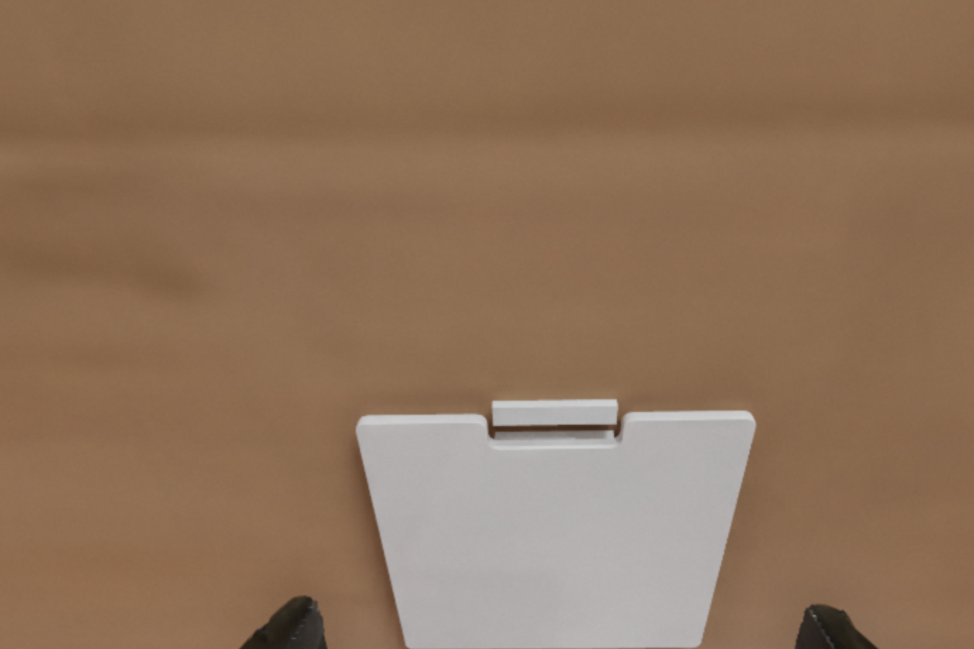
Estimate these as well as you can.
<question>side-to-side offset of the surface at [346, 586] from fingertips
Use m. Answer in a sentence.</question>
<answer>The off-center distance of the surface at [346, 586] from the gripper centerline is 0.039m to the left.</answer>
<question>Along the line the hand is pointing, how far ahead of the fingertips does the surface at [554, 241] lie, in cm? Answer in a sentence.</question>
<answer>The forward offset of the surface at [554, 241] from the gripper's fingertips along the tool axis is 1.1cm.</answer>
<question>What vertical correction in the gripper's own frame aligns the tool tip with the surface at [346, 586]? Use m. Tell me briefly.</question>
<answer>It's 0.012m down.</answer>
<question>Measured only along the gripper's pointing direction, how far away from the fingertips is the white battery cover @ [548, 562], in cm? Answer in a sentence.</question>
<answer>Ignoring sideways offset, the white battery cover @ [548, 562] is ahead of the fingertips along the approach axis by 1.3cm.</answer>
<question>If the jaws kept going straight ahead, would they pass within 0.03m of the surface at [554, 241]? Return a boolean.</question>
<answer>False</answer>
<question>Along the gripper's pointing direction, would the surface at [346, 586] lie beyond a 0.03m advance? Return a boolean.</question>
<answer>False</answer>
